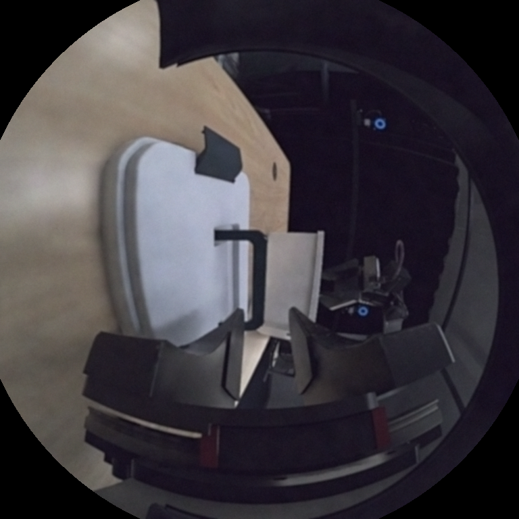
lateral move to align with the white box lid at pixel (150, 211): 6 centimeters left.
lateral move to align with the spot at pixel (159, 226): 6 centimeters left.
lateral move to align with the spot at pixel (193, 117): 7 centimeters left.
lateral move to align with the spot at pixel (207, 297): 5 centimeters left.
gripper approach offset of the spot at pixel (193, 117): 12 centimeters.
approach-axis distance from fingertips to the spot at pixel (207, 297): 2 centimeters.
